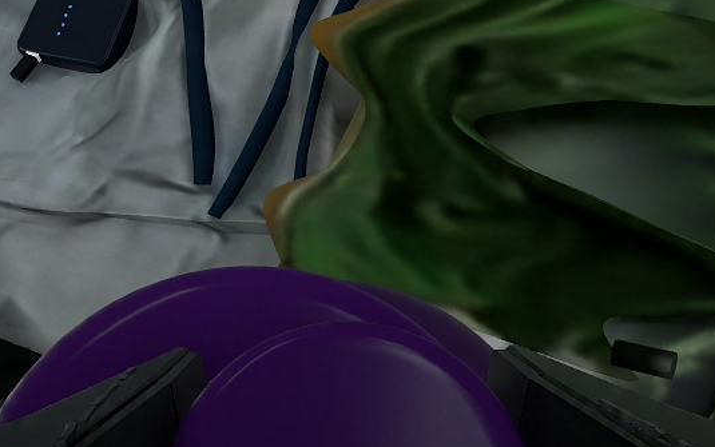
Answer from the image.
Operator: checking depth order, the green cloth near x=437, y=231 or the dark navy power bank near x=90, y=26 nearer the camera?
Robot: green cloth
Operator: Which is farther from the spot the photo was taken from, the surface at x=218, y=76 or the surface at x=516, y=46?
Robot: surface at x=218, y=76
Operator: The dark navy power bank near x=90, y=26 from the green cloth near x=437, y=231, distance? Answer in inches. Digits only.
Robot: 10.6
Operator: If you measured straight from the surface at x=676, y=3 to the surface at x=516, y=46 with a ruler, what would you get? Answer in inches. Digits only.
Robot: 3.7
